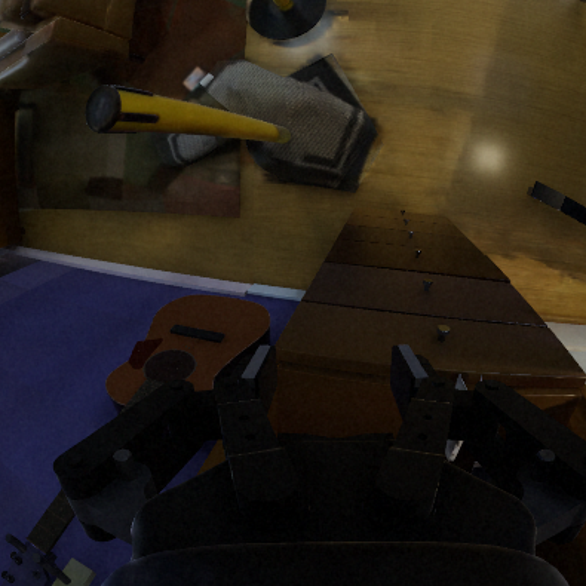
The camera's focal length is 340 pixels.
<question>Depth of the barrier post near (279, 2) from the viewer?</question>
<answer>98.6 centimetres.</answer>
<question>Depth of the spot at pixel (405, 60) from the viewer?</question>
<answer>104.7 centimetres.</answer>
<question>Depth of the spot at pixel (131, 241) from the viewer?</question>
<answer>167.6 centimetres.</answer>
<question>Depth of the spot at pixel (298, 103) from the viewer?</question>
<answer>116.7 centimetres.</answer>
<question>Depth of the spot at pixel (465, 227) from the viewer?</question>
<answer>124.0 centimetres.</answer>
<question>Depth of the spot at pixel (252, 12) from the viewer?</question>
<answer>107.1 centimetres.</answer>
